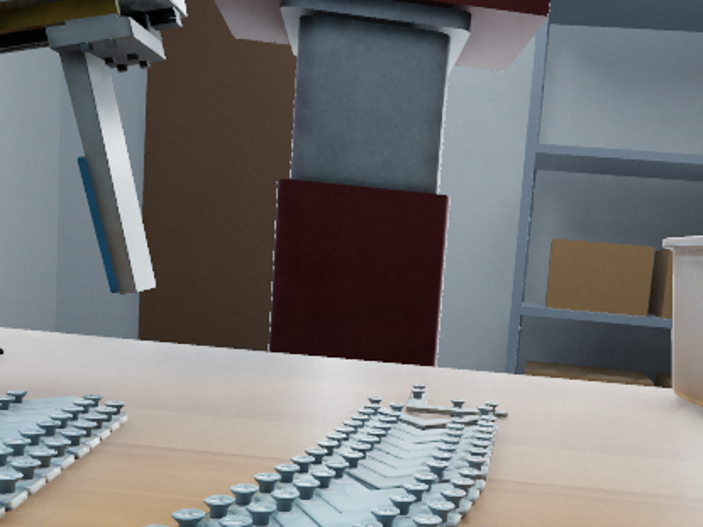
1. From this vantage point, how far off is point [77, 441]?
21.6 centimeters
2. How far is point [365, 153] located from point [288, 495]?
47.1 centimeters
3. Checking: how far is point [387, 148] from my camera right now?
61.7 centimeters
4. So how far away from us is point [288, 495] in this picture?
16.7 centimeters
